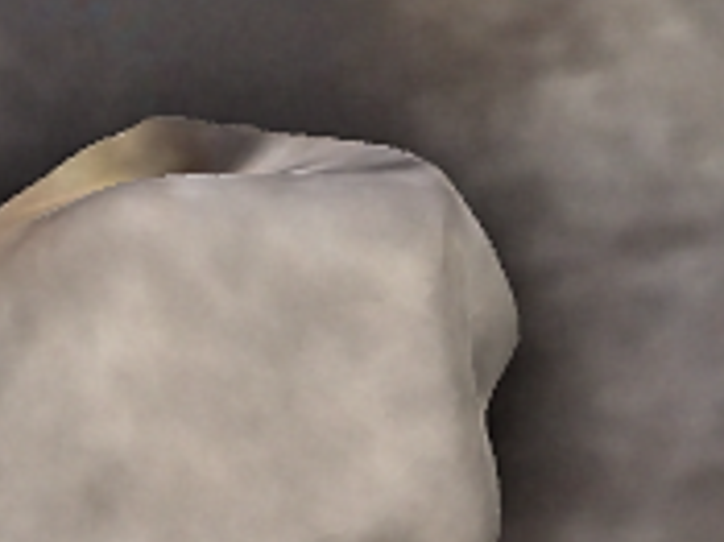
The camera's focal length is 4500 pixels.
The surface at (577, 316) sits 33 centimeters from the camera.
The surface at (237, 494) sits 32 centimeters from the camera.
The surface at (701, 399) sits 33 centimeters from the camera.
